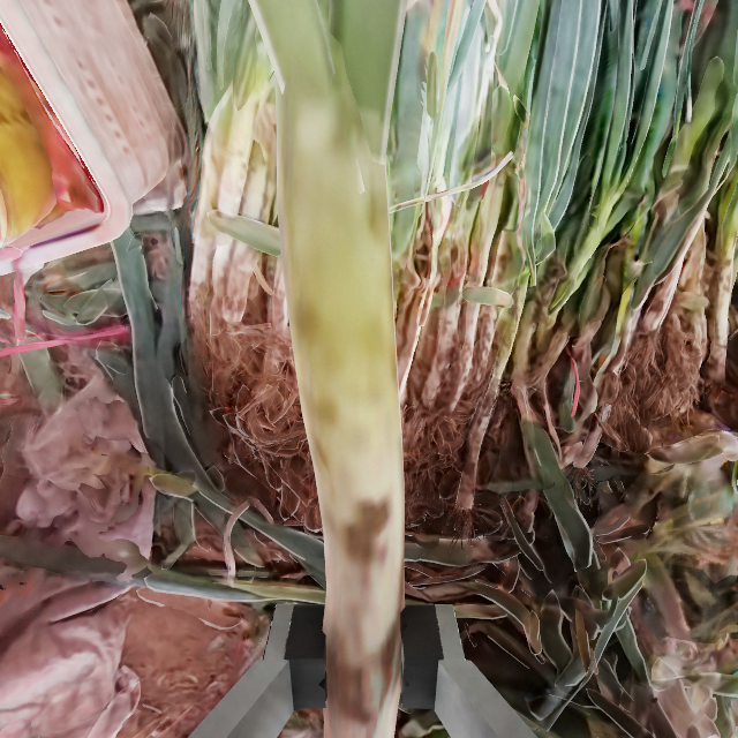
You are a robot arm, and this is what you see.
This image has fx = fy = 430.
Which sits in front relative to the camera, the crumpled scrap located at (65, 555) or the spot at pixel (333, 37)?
The crumpled scrap located at (65, 555) and the spot at pixel (333, 37) differ in depth, and the closer of them is the spot at pixel (333, 37).

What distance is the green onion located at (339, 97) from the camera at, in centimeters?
In camera coordinates, the green onion located at (339, 97) has a depth of 8.4 cm.

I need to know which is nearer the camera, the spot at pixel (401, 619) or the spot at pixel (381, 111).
Weighing the spot at pixel (401, 619) against the spot at pixel (381, 111) for camera distance, the nearer is the spot at pixel (381, 111).

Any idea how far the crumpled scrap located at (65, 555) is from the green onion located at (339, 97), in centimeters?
Taking depth into account, the crumpled scrap located at (65, 555) and the green onion located at (339, 97) are 67.7 cm apart.

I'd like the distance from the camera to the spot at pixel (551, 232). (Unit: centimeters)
The range from the camera to the spot at pixel (551, 232) is 51.8 cm.

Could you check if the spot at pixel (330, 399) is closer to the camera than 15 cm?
Yes

